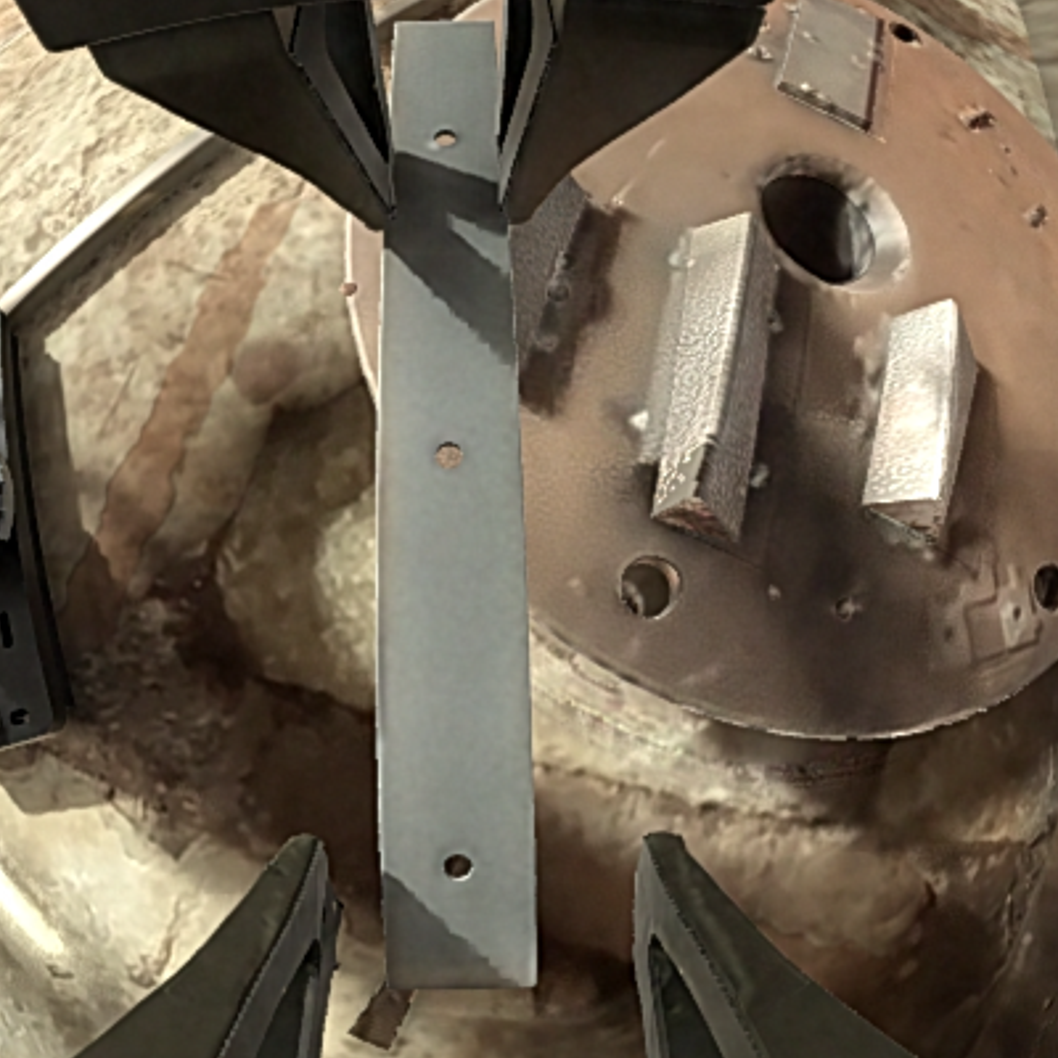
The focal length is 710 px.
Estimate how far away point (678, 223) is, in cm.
21.2
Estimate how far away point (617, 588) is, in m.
0.182
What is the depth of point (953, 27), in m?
0.353
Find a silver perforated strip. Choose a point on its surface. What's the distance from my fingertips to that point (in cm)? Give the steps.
Where the fingertips would meet: pixel (483, 868), depth ~ 8.8 cm
Silver perforated strip: pixel (458, 387), depth ~ 11.0 cm
Forward = object depth - fingertip depth = 11.0 - 8.8 = 2.2 cm
Right of the fingertips ~ -0.4 cm
Down from the fingertips ~ -6.8 cm
Distance = sqrt(forward**2 + right**2 + down**2) = sqrt(2.2**2 + (-0.4)**2 + (-6.8)**2) = 7.2 cm
